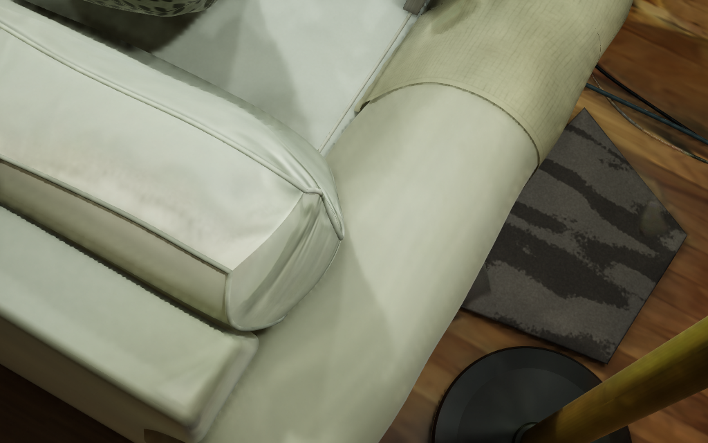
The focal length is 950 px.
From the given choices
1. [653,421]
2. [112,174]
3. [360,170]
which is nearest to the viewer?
[112,174]

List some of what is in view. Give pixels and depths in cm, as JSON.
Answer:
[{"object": "sofa back cushion", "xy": [73, 133], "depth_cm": 87.9}, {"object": "beige cloth", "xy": [549, 48], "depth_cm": 119.4}]

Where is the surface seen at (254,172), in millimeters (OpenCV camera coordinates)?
(-91, -45, 871)

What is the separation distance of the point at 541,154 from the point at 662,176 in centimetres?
77.9

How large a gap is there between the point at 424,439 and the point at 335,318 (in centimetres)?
69.0

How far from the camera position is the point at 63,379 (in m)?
1.134

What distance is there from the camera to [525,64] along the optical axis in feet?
3.856

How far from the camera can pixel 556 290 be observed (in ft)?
5.728

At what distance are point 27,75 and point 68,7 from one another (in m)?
0.497

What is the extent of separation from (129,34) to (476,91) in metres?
0.532

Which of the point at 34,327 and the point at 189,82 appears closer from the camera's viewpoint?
the point at 34,327

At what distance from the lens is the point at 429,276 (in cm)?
107.9

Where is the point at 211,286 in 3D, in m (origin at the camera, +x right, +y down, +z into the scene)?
(-0.129, 0.059, 0.863)

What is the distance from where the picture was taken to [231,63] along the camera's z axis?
1371 mm

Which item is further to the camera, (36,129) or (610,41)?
(610,41)

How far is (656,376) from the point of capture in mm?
1046

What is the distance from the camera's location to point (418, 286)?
3.516 feet

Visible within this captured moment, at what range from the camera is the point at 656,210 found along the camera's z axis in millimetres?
1825
